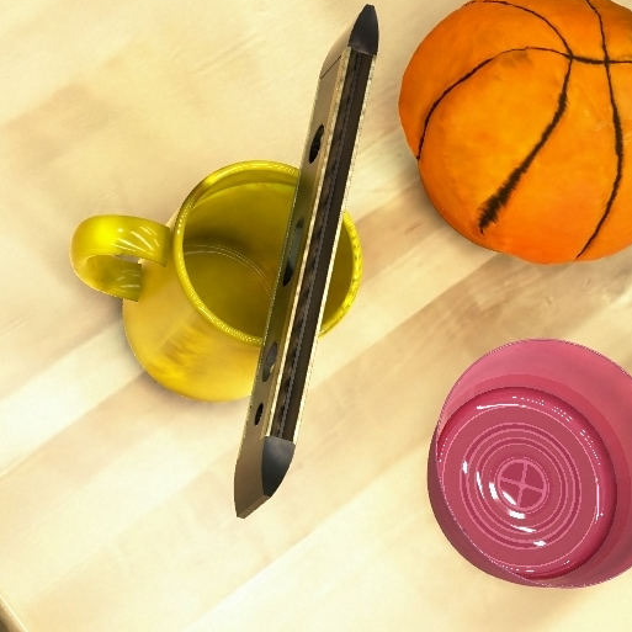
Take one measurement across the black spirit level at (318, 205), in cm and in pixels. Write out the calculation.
Real span ≈ 23.1 cm
Edge pixels: (253, 512), (361, 9)
Span in the image = √((361 − 253)² + (512 − 9)²) = 514 px
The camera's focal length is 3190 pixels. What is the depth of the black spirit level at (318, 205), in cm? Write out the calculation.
Distance = focal length × real span ÷ span in the image = 3190 × 23.1 ÷ 514 = 143.4 cm
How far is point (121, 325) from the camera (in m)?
1.476
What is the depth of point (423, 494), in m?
1.499
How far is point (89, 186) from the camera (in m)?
1.493
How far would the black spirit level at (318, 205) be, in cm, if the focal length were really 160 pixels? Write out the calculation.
Distance = focal length × real span ÷ span in the image = 160 × 23.1 ÷ 514 = 7.2 cm
